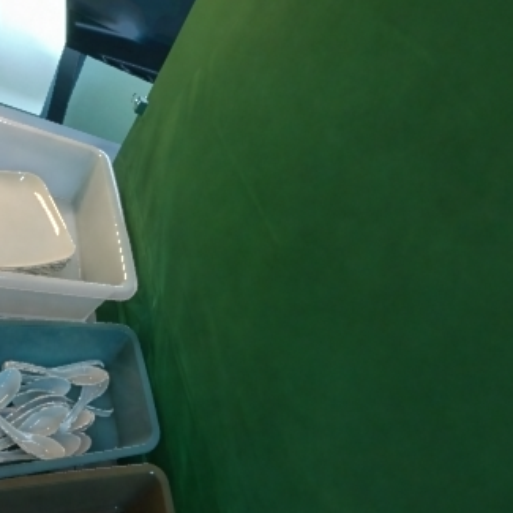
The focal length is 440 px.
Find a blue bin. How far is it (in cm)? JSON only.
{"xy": [46, 351], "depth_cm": 72.4}
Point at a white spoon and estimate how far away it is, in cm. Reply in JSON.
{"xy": [93, 390], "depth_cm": 76.1}
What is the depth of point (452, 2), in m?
0.417
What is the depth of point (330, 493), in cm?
45.5
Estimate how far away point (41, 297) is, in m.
0.727
